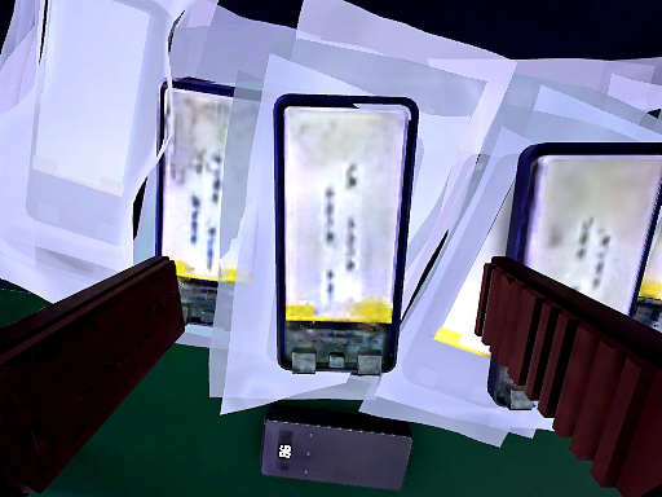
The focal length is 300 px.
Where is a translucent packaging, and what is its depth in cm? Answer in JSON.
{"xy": [547, 101], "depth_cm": 15.0}
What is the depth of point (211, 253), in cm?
17.1
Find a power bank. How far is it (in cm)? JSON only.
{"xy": [384, 454], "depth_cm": 27.5}
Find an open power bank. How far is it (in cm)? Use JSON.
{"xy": [357, 227], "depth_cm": 14.1}
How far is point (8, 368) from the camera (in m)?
0.04
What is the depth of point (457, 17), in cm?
20.8
